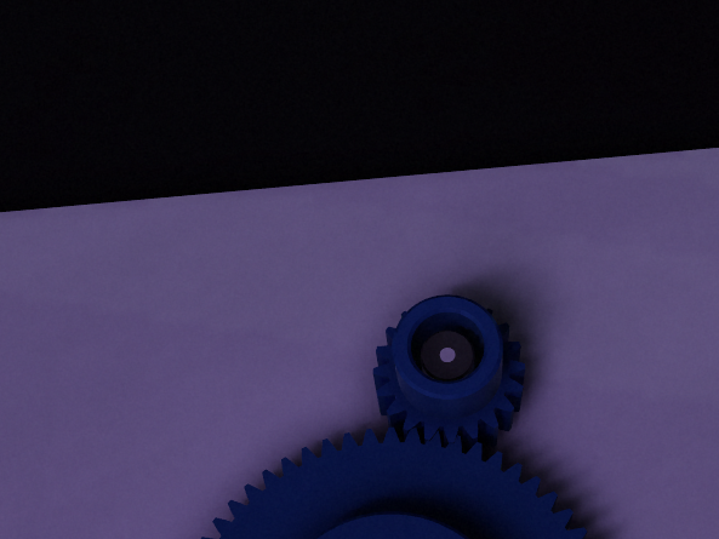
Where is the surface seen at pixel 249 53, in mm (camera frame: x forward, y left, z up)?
(255, 20, 38)

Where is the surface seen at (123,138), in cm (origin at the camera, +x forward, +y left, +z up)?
(25.0, 4.1, 2.3)

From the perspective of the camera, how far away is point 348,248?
232 mm

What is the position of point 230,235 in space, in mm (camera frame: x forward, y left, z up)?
(234, 21, 6)

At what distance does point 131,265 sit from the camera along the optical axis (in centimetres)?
23.4

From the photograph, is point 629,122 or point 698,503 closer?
point 698,503

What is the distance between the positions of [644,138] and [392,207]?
0.045m

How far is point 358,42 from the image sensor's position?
0.833 feet

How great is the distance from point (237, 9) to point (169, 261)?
0.053 metres

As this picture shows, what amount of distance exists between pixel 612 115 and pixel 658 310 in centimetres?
3.9

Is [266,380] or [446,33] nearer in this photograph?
[266,380]

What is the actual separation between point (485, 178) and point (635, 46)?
0.130ft

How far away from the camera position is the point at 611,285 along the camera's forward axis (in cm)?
22.6

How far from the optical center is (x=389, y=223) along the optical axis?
0.233 m

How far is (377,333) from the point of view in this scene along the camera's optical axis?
0.226 m

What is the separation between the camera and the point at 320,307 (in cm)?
22.8

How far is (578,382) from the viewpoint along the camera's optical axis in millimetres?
220

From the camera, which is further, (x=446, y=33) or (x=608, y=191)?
(x=446, y=33)

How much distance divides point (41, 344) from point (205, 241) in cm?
3.0

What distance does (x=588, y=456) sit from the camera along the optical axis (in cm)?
21.6

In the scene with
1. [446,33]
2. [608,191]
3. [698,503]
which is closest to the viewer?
[698,503]

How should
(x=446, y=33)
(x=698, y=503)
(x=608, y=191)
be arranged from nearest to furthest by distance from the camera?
(x=698, y=503) → (x=608, y=191) → (x=446, y=33)
